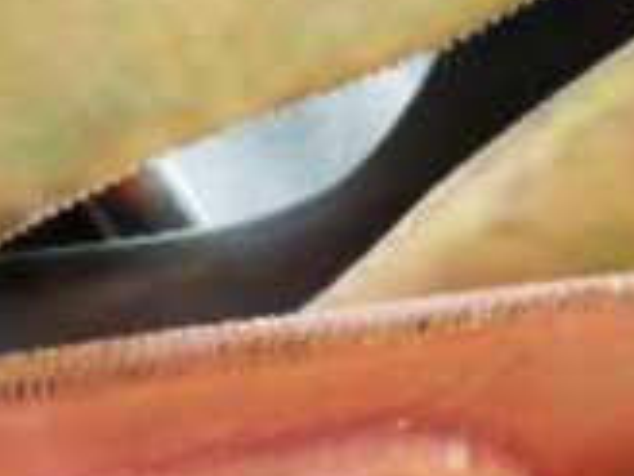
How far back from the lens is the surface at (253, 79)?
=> About 148 millimeters
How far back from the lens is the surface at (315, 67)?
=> About 148 millimeters
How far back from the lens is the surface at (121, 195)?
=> About 176 millimeters
